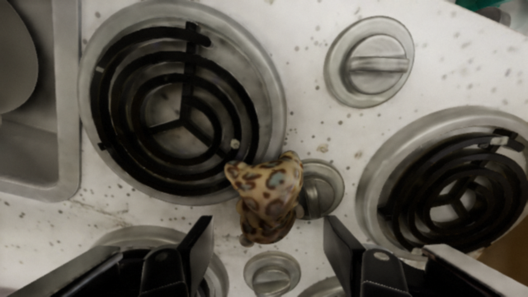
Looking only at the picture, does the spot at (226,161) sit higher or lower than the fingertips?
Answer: higher
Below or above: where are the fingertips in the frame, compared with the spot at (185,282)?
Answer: above
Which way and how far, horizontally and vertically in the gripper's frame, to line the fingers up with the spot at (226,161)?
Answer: 2.7 centimeters to the left / 3.7 centimeters up
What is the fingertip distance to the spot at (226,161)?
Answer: 4.8 centimeters
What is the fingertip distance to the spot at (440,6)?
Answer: 16.4 centimeters
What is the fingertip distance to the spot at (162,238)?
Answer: 9.9 centimeters
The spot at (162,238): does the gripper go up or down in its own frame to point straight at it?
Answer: down
